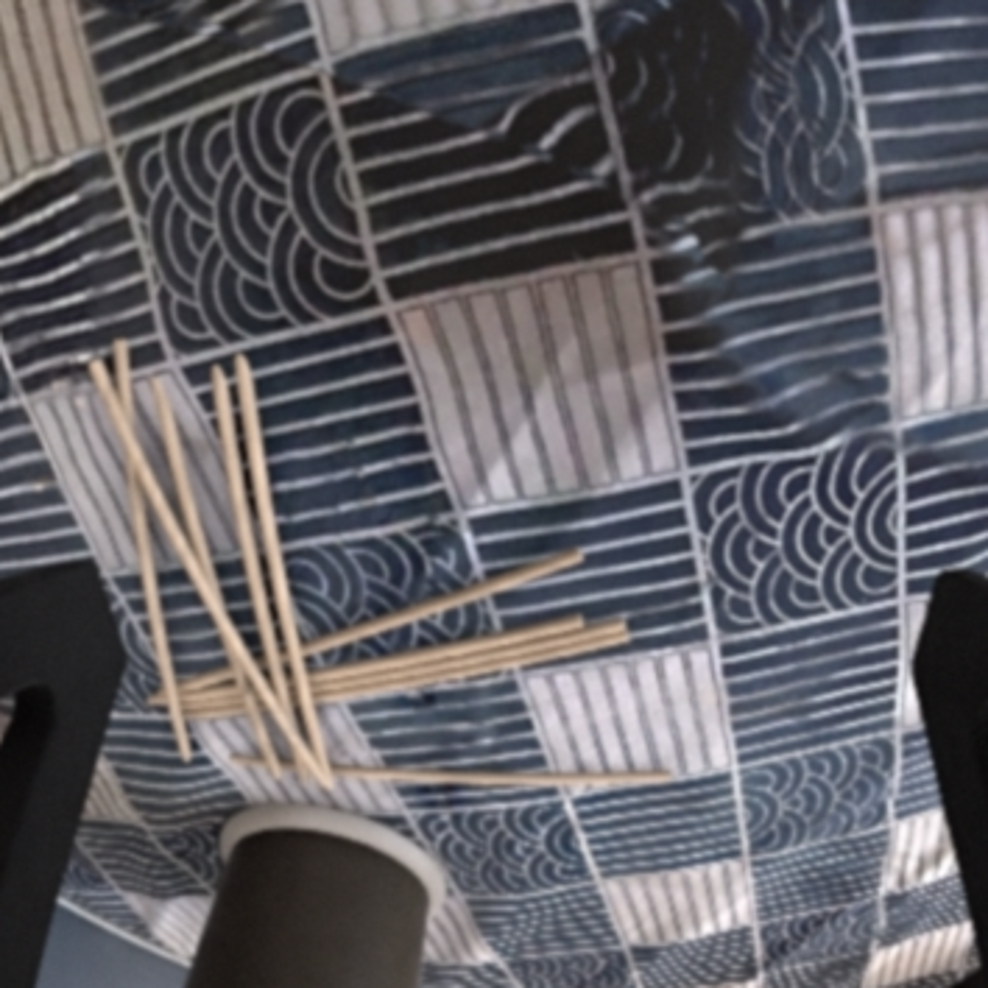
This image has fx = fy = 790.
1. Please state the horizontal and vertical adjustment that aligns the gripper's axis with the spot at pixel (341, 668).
8.1 centimeters left; 15.6 centimeters down
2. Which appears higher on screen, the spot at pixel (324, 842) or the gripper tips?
The gripper tips
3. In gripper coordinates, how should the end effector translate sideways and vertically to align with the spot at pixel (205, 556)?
12.6 centimeters left; 10.3 centimeters down
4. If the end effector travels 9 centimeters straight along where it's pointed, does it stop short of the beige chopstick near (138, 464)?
Yes
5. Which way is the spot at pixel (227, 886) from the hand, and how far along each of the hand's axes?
15.0 centimeters left; 27.1 centimeters down; 12.4 centimeters forward
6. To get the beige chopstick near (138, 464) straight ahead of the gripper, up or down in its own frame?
Down
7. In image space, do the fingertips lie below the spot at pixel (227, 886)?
No
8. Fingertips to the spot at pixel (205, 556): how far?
22.9 centimeters
